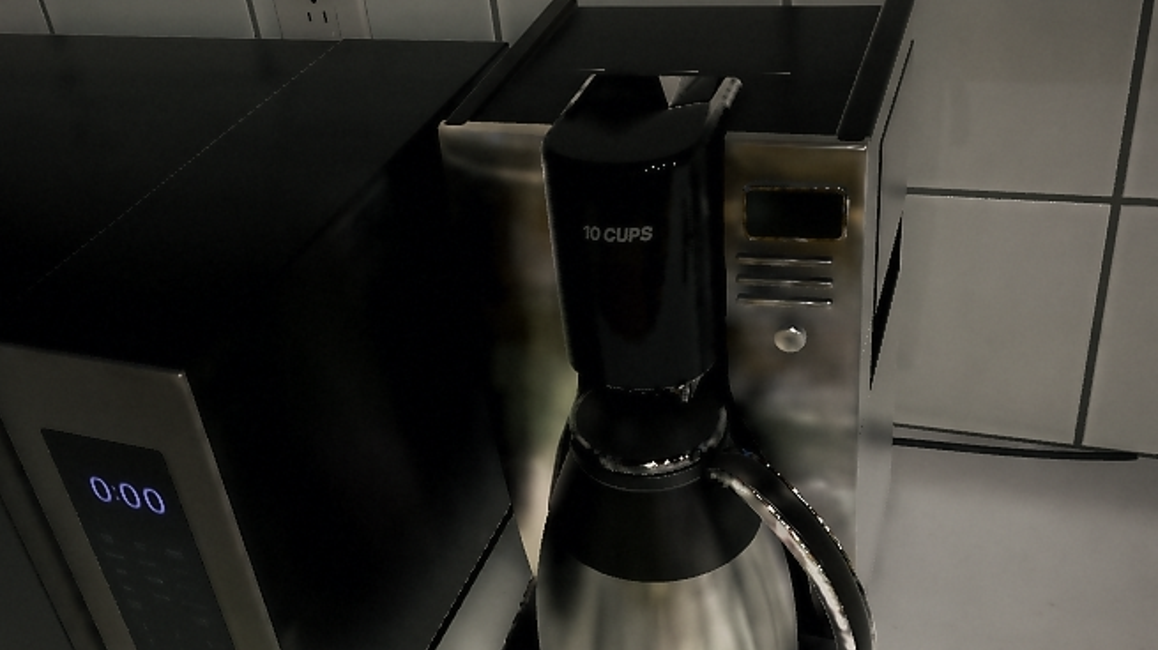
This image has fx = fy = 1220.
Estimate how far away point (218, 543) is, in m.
0.578
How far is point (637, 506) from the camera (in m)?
0.623
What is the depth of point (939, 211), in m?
0.809
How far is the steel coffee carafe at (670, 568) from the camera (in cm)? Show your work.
True size ≈ 17.2 cm
Endpoints: (537, 573), (849, 562)
Apparent size = √((849 - 537)² + (573 - 562)²) = 312 px
Depth = focal length × true size / apparent size = 1220 × 17.2 / 312 = 67.3 cm
